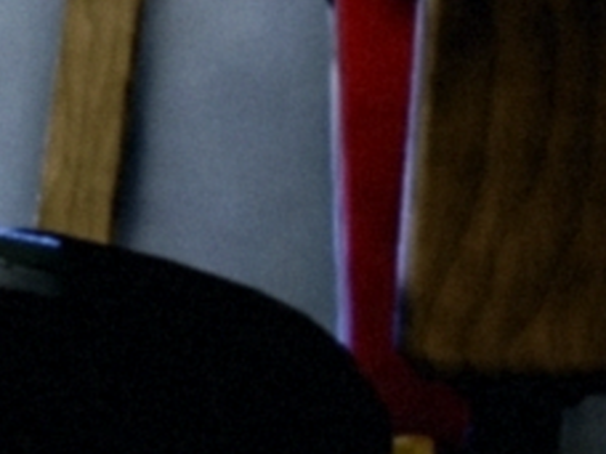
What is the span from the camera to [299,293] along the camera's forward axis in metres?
0.224

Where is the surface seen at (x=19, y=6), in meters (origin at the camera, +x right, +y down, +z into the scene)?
(-0.066, -0.053, 0.252)

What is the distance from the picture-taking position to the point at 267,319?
0.077 m

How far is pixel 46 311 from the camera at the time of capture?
6.5 cm

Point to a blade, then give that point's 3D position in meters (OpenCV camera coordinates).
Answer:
(498, 436), at (0.017, 0.018, 0.081)

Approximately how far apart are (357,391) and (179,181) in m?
0.161

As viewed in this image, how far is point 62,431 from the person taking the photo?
0.211 feet

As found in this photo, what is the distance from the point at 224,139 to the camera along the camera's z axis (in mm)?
234

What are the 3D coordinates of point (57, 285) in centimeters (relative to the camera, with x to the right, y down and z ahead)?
(-1.6, 0.4, 6.7)

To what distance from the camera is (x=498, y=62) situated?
7.9 centimetres

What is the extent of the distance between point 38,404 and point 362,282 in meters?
0.096

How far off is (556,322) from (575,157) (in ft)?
0.044

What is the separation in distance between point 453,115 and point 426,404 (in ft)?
0.269

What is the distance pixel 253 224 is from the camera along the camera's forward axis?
0.751 feet

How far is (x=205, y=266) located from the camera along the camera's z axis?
23.0 cm
